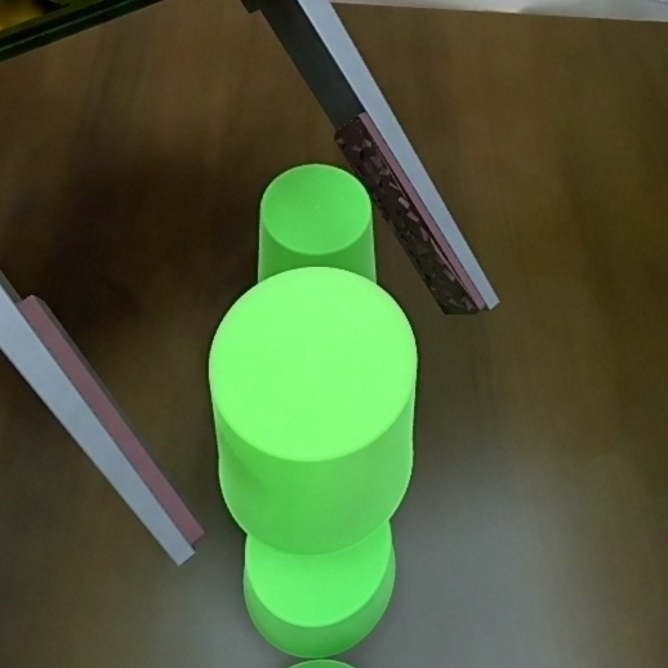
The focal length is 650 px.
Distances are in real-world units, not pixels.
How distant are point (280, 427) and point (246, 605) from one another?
0.168 metres

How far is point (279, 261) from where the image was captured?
25.8cm

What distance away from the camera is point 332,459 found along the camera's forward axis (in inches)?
5.24

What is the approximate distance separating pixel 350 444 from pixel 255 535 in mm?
84

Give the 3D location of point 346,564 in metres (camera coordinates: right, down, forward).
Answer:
(0.006, 0.065, 0.205)

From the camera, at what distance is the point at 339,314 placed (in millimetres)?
144

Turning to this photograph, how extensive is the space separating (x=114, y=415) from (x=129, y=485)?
0.50 inches

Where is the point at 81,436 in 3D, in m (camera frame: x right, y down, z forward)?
(-0.042, 0.016, 0.127)

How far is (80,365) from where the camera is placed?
0.419 ft

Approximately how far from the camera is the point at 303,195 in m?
0.256

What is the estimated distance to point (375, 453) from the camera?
0.142m

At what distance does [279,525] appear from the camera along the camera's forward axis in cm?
18.0

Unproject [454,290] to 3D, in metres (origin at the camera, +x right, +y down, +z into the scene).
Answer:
(0.030, -0.011, 0.155)

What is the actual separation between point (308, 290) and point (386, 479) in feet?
0.175

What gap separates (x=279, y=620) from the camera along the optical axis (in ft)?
0.675

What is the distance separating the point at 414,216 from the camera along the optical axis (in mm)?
149

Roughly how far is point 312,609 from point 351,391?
0.299ft

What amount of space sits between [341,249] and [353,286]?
10.2 cm
